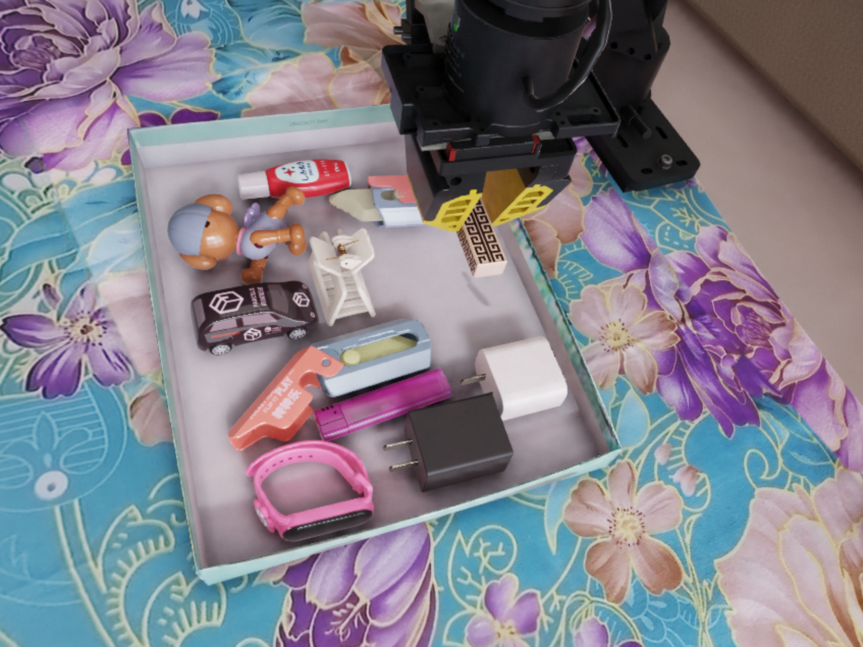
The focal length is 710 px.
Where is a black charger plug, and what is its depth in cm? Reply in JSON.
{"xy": [478, 444], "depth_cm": 39.4}
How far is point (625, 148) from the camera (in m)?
0.569
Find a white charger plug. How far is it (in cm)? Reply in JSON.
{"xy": [522, 366], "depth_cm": 42.9}
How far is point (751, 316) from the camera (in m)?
0.525
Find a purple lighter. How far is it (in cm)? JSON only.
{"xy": [357, 413], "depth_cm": 41.1}
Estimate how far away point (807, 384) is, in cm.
50.1
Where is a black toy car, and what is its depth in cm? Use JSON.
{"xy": [225, 317], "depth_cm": 40.8}
